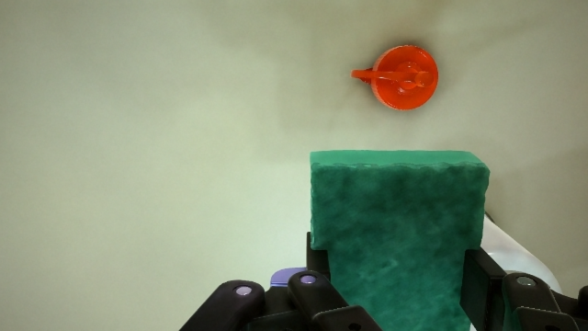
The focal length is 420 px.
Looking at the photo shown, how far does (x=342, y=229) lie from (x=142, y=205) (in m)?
0.207

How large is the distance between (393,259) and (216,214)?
18.6 centimetres

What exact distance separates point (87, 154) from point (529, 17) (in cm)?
32.0

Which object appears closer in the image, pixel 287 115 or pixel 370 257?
pixel 370 257

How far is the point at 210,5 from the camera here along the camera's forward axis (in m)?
0.276

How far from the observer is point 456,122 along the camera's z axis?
0.294 meters

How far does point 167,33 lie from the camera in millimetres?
280

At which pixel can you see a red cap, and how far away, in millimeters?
[413,66], 267 millimeters

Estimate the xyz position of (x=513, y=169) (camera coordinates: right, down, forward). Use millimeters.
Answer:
(159, 3, 302)

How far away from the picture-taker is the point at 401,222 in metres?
0.144

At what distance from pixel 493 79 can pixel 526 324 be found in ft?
0.765

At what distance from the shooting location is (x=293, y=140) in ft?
0.972

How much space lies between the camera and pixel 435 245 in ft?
0.476

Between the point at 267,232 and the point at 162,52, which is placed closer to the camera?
the point at 162,52

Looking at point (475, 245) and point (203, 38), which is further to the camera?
point (203, 38)

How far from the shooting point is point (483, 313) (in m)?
0.131

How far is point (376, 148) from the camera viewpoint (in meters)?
0.298

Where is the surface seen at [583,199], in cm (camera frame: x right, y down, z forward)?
(21.4, 2.5, 30.7)
